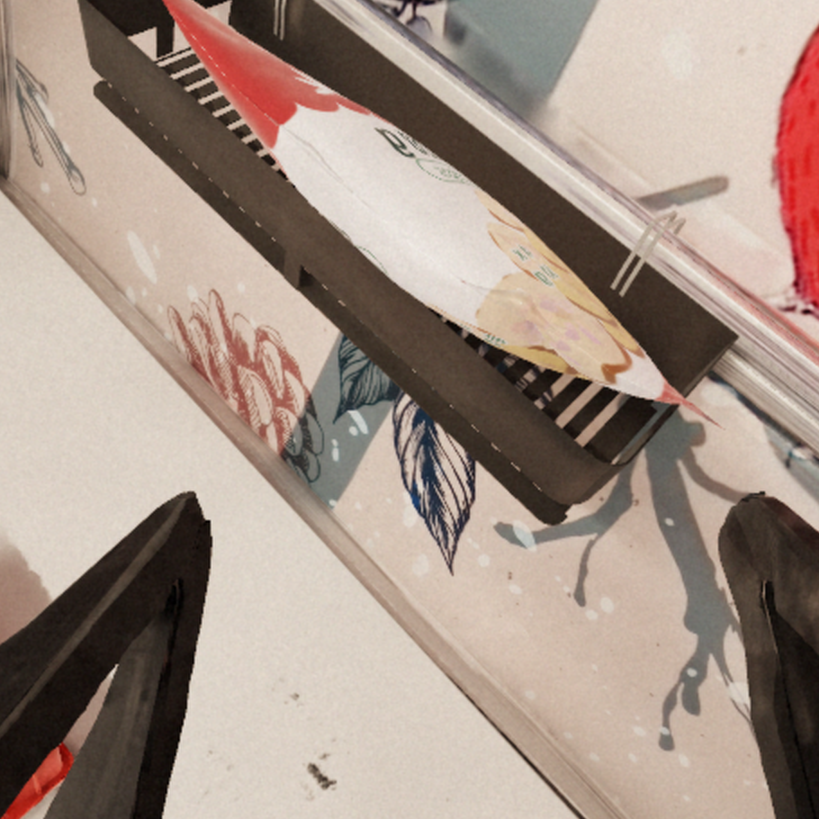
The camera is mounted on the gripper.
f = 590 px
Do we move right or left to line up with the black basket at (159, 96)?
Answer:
left
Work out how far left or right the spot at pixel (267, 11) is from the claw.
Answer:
left by 122 mm
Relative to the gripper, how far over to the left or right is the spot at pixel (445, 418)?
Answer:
left by 4 mm
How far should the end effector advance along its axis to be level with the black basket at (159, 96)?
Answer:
around 285 mm
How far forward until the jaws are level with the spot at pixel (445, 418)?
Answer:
around 155 mm
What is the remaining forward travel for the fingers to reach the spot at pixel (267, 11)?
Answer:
around 399 mm
